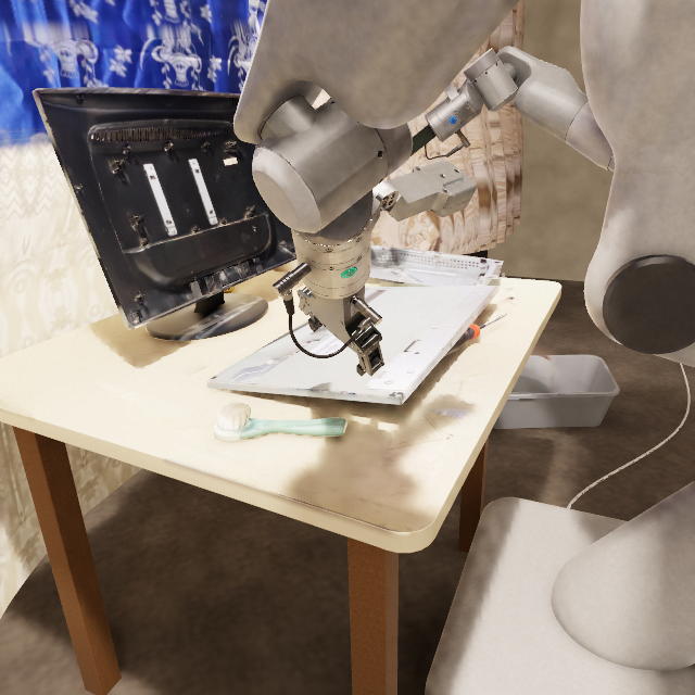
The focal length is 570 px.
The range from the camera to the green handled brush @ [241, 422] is 608 millimetres.
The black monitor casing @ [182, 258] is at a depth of 852 millimetres.
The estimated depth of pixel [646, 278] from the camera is 576 millimetres.
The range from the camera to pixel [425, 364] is 680 millimetres.
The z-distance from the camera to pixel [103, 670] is 993 millimetres.
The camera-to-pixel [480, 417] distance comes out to 641 millimetres.
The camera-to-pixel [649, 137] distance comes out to 547 millimetres.
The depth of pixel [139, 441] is 612 millimetres.
